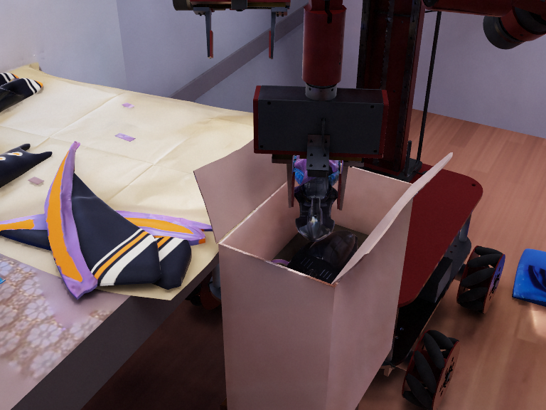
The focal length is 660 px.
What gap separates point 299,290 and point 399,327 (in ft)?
2.641

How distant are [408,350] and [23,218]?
0.921 metres

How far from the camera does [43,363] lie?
722mm

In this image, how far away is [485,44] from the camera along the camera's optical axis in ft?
8.510

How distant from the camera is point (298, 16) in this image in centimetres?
268.4

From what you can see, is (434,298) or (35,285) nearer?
(35,285)

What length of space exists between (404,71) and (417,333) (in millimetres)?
617

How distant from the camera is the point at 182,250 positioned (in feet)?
2.834

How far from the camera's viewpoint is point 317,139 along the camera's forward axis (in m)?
0.797

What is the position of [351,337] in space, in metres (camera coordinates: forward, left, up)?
(0.914, -0.110, -0.185)

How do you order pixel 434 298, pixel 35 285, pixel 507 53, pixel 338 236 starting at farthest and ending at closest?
1. pixel 507 53
2. pixel 434 298
3. pixel 338 236
4. pixel 35 285

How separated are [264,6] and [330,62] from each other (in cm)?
34.3

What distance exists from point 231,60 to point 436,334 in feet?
3.960

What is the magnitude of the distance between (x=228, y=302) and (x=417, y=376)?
0.758 metres

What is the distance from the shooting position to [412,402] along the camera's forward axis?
148.8cm

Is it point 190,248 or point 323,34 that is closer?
point 323,34

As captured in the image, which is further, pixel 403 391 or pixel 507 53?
pixel 507 53

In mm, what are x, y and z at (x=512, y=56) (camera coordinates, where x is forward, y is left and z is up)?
(2563, -938, 580)

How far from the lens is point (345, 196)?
41.43 inches

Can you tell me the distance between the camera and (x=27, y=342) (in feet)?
2.455

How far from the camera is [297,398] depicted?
3.046ft

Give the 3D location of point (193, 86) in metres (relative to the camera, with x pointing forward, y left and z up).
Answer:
(2.066, 0.252, 0.373)

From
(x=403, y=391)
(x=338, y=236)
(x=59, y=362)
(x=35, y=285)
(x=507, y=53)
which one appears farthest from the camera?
(x=507, y=53)
